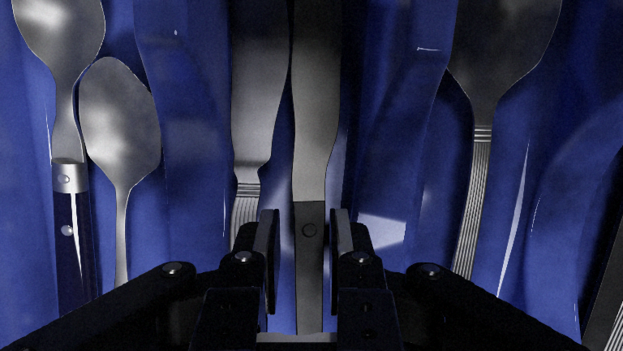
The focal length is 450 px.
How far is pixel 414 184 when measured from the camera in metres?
0.161

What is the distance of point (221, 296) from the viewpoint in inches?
3.88

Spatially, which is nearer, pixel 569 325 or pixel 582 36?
pixel 582 36

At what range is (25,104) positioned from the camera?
0.497ft

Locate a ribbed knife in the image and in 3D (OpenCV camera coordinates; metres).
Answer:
(256, 126), at (-0.019, -0.017, 0.156)

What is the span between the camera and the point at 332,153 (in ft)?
0.538

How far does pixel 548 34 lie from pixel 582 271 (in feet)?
0.319

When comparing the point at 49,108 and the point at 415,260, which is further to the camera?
the point at 415,260

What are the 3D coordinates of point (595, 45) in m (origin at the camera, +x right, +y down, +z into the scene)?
(0.088, -0.040, 0.138)

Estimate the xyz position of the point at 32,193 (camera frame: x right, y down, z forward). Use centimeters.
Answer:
(-9.8, 0.6, 15.8)

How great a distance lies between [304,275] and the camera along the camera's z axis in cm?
17.0

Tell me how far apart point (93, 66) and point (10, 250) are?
0.068 m

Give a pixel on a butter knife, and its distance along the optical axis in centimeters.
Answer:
[307,56], 14.9 centimeters

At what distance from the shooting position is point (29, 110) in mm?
154

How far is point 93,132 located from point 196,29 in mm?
63

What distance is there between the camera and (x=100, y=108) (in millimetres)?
151

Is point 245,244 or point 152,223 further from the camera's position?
point 152,223

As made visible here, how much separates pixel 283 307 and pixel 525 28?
0.447ft

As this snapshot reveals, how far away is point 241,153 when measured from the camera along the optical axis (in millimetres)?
159

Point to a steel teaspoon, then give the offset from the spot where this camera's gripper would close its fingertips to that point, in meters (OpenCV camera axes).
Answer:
(114,92), offset (-0.062, -0.049, -0.022)
